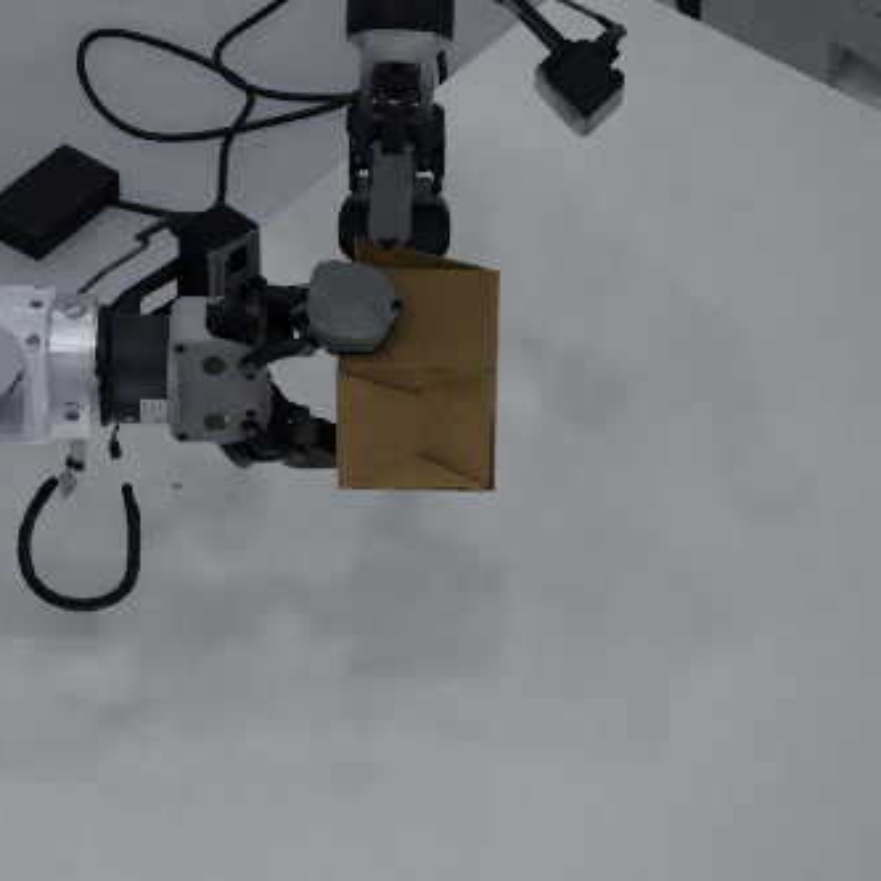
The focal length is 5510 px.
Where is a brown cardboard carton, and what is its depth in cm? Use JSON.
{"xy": [448, 324], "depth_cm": 281.1}
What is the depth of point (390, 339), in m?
2.80
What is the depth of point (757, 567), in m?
3.00
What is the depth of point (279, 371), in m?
3.13
